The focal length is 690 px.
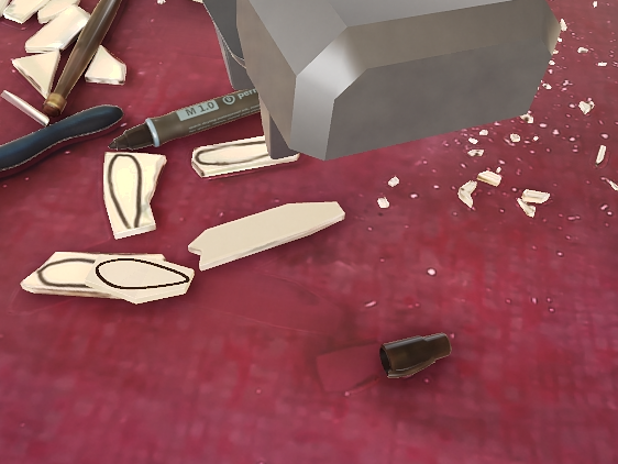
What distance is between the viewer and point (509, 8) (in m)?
0.136

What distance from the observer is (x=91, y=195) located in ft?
1.157

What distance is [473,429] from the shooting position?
10.86 inches

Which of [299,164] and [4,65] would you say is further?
[4,65]

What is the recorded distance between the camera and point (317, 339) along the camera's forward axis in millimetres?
301

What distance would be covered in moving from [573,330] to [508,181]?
0.301ft

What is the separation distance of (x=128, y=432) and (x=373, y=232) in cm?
14.6

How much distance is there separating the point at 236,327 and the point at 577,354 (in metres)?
0.148

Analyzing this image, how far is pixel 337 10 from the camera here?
12.8 cm

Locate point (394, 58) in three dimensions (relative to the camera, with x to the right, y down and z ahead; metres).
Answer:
(0.016, -0.032, 0.128)

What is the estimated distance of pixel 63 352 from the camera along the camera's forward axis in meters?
0.297

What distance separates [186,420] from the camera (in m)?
0.278

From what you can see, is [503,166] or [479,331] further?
[503,166]

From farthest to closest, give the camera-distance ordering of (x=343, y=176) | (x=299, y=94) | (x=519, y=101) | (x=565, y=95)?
1. (x=565, y=95)
2. (x=343, y=176)
3. (x=519, y=101)
4. (x=299, y=94)

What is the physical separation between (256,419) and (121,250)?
0.109 meters

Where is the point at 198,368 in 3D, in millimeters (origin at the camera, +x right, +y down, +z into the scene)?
(-46, 58, 292)

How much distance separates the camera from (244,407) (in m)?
0.281

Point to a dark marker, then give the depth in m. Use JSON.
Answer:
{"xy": [159, 135], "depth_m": 0.366}

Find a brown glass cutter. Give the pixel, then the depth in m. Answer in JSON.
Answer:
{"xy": [67, 79], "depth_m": 0.394}

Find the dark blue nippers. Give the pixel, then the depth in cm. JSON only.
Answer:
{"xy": [70, 126], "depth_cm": 36.8}
